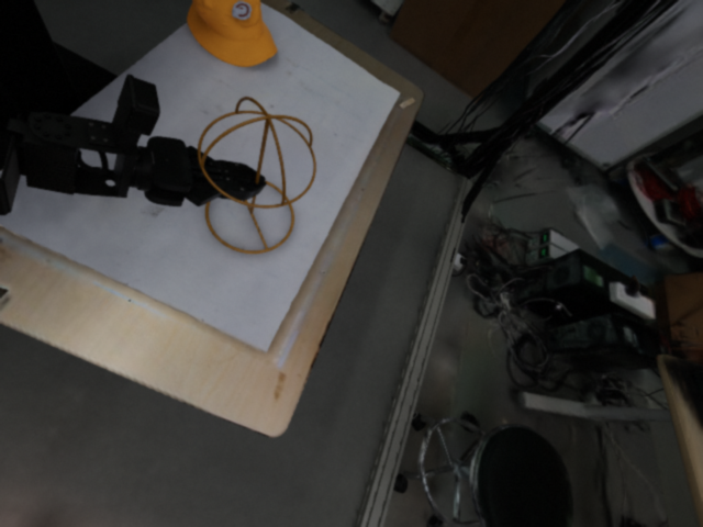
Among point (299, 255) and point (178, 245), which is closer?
point (178, 245)

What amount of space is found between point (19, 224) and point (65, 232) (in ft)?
0.194

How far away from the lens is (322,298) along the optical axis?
66.0 centimetres

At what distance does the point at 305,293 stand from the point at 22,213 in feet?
1.517

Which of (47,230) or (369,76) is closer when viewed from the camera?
(47,230)

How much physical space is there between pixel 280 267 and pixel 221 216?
14.5 centimetres

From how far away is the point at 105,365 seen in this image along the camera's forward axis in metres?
0.500

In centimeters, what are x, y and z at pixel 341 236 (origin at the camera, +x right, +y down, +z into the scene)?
(-2.3, -5.9, 72.5)

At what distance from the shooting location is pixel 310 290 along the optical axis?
25.86 inches

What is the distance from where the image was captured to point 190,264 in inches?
22.45

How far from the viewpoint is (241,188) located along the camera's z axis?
505 mm

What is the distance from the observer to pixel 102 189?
1.431 feet

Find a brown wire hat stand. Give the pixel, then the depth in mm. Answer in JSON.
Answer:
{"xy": [268, 118], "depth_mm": 402}

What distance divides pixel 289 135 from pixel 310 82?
0.609 ft

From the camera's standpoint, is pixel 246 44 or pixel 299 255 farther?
pixel 246 44

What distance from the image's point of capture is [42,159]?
355 millimetres

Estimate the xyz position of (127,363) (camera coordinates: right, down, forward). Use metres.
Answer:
(-0.345, 0.155, 0.510)

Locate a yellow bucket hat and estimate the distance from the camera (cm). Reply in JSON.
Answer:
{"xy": [226, 26], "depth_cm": 71.6}

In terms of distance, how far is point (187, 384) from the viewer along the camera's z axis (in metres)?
0.529
